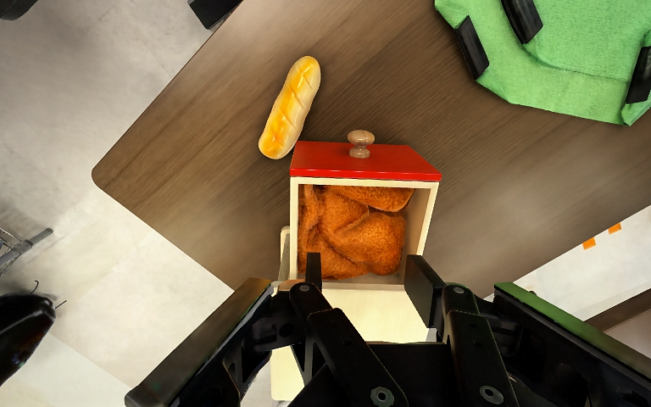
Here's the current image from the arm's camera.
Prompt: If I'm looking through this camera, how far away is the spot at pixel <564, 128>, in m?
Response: 0.305 metres

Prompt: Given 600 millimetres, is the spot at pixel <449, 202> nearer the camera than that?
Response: yep

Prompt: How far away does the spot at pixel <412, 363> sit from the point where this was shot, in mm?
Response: 85 millimetres

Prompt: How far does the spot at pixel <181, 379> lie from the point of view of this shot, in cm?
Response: 6.9 centimetres

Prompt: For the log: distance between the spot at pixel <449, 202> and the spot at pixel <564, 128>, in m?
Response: 0.134 metres

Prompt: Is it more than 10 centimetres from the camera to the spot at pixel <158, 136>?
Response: yep

